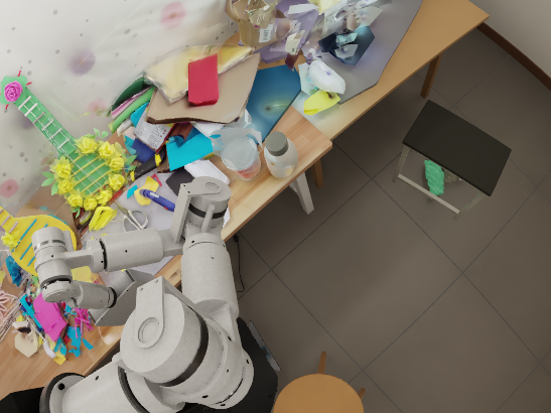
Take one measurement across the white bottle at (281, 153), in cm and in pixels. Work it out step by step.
Actual size ≈ 8.5 cm
Edge pixels: (265, 159), (296, 149)
Size in pixels = √((296 − 265)² + (159 − 149)²) = 33 px
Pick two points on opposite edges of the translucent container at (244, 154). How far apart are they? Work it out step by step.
Actual size ≈ 11.7 cm
Edge pixels: (235, 128), (235, 172)
Size in pixels = 172 − 128 = 44 px
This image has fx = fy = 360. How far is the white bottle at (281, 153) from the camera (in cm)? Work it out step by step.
Distance = focal length × actual size / size in pixels = 360 × 8.5 / 33 = 92.7 cm
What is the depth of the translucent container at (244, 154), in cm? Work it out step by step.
Distance = focal length × actual size / size in pixels = 360 × 11.7 / 44 = 95.7 cm
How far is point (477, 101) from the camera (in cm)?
179.9
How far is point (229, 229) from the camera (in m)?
1.003
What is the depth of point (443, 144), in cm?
129.6
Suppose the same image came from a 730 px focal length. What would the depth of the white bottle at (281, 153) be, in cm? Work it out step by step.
Distance = focal length × actual size / size in pixels = 730 × 8.5 / 33 = 188.0 cm
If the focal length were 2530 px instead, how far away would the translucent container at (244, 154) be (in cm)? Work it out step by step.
Distance = focal length × actual size / size in pixels = 2530 × 11.7 / 44 = 672.8 cm
